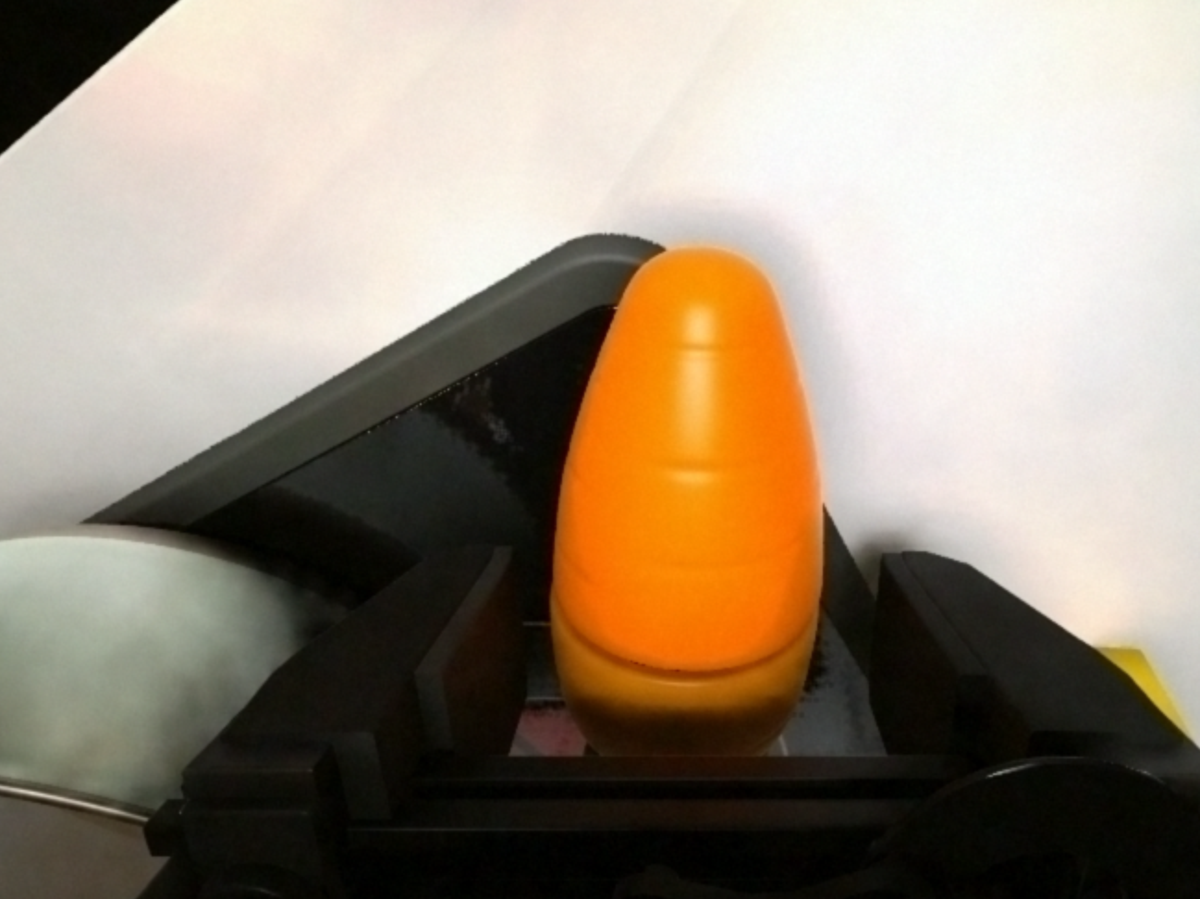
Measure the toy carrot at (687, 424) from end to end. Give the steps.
Actual span ≈ 4.7 cm
Opposite edges: (687, 246), (687, 671)
Apparent span = 671 − 246 = 425 px
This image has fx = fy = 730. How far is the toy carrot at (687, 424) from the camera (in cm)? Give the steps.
Distance from the camera = focal length × actual span ÷ apparent span = 730 × 4.7 ÷ 425 = 8.1 cm
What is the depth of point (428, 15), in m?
0.081
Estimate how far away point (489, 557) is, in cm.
10.0
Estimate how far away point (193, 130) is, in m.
0.088
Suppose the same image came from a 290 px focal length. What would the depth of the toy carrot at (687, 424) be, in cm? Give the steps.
Distance from the camera = focal length × actual span ÷ apparent span = 290 × 4.7 ÷ 425 = 3.2 cm
